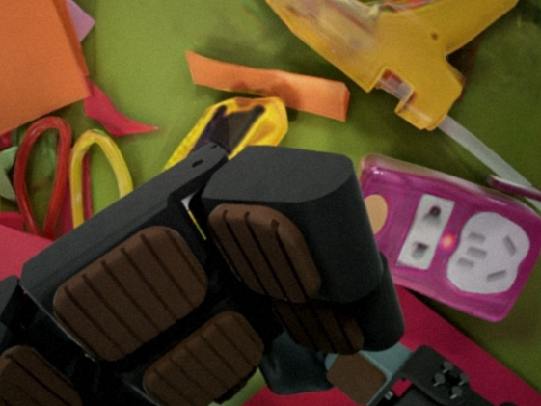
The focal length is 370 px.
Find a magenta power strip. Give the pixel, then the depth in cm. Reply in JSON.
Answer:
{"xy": [481, 240], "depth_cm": 14.8}

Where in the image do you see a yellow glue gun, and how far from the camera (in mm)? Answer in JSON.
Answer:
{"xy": [362, 43], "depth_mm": 150}

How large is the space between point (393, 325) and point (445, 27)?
0.457ft

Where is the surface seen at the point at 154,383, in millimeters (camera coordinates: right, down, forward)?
(-22, 35, 64)

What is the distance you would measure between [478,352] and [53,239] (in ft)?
0.94

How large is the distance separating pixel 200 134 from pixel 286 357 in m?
0.11

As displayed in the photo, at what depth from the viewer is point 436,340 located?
0.20 m

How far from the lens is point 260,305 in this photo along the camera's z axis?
8.2 centimetres

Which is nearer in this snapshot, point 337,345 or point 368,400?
point 337,345

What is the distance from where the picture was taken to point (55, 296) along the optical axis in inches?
2.00

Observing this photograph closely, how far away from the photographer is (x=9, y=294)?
52 mm

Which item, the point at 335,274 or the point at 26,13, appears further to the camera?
the point at 26,13

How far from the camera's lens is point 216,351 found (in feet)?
0.23

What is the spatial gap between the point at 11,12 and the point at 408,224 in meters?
0.25

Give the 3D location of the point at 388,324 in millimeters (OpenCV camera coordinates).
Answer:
(22, 23, 65)

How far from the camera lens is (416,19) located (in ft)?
0.47

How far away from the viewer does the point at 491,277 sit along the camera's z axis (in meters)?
0.15

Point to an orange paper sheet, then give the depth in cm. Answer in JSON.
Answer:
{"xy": [1, 34], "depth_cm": 17.3}

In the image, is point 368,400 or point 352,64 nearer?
point 368,400

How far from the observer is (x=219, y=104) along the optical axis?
6.95 inches

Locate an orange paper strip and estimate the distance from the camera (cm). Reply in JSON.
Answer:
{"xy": [234, 78], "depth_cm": 17.9}
